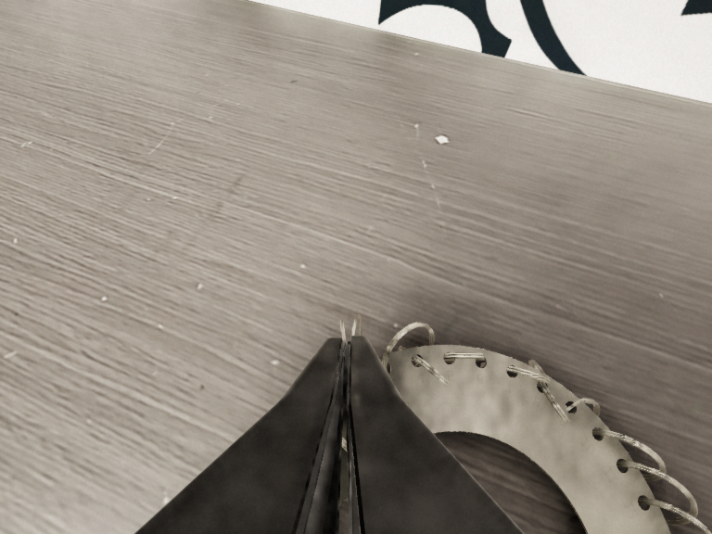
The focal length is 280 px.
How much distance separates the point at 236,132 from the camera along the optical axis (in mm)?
184

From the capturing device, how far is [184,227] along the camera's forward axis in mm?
152

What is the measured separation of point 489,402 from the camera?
95 mm

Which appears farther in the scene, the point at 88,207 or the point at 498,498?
the point at 88,207

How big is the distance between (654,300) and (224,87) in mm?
287

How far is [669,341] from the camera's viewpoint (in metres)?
0.127

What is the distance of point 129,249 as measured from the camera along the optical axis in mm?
146

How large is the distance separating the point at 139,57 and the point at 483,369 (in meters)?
0.315

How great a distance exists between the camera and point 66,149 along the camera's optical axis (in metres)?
0.176

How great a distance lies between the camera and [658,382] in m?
0.120

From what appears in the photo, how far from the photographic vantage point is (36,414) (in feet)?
0.373

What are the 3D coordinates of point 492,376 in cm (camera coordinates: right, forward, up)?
(4.7, 9.8, -3.8)

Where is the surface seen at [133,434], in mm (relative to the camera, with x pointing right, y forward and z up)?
(-88, 111, -66)

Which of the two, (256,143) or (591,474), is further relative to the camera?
(256,143)

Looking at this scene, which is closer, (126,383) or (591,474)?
(591,474)

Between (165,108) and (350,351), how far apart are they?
22.3 centimetres

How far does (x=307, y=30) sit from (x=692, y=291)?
31.4cm
